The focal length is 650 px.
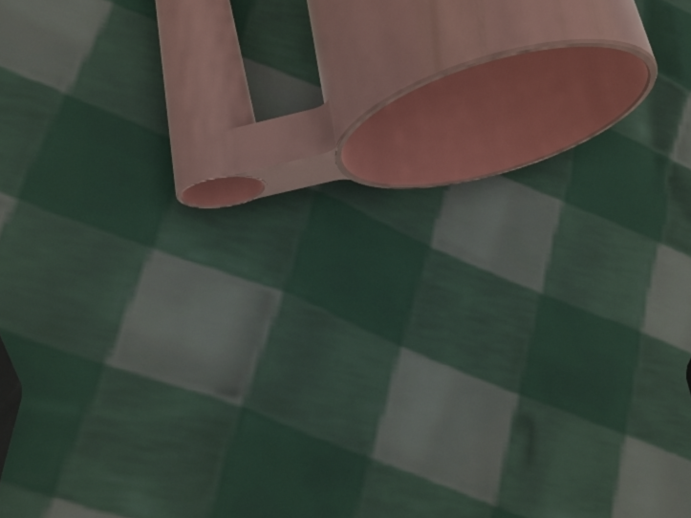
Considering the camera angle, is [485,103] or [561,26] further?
[485,103]

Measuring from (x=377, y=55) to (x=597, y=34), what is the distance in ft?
0.138

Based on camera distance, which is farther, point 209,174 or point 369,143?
point 369,143

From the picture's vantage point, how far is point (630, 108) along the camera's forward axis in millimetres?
162

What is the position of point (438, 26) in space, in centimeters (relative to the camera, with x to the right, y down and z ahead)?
(1.8, -4.4, 12.6)

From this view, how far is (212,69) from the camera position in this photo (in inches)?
6.32

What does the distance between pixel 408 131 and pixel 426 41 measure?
0.067 m

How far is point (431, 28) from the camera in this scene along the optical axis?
0.126 metres

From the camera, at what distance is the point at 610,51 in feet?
0.541

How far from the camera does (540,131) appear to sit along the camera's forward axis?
0.187 meters

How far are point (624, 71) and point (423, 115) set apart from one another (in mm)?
57

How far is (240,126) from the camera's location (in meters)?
0.159

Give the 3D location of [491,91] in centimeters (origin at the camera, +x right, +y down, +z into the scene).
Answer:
(4.3, -5.0, 19.5)

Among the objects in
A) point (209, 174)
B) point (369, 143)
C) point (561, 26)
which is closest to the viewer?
point (561, 26)

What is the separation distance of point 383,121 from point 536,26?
7.2 cm

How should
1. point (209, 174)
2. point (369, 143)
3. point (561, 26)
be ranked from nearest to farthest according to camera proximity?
point (561, 26) → point (209, 174) → point (369, 143)

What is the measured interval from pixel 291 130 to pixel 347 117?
0.018 m

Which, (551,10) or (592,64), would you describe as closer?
(551,10)

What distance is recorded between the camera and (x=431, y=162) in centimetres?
19.3

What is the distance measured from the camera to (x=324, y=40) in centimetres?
15.0

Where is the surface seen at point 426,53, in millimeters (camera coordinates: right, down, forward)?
(16, -39, 126)

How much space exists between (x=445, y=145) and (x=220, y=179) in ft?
0.221

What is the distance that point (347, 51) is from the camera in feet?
0.461
